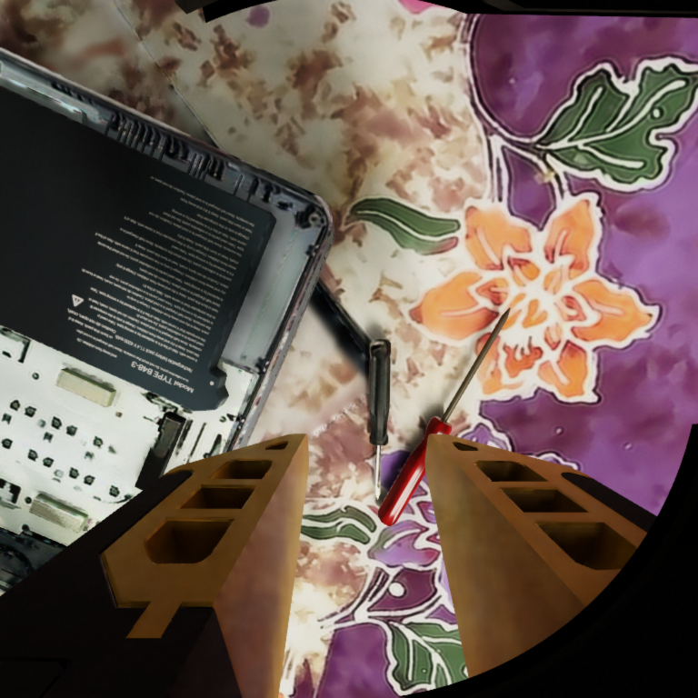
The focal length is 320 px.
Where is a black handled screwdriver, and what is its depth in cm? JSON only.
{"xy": [379, 370], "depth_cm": 14.7}
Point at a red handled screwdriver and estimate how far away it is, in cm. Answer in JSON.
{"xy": [410, 485], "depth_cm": 15.1}
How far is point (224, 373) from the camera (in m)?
0.13
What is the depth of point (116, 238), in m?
0.12
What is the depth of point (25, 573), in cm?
14.7
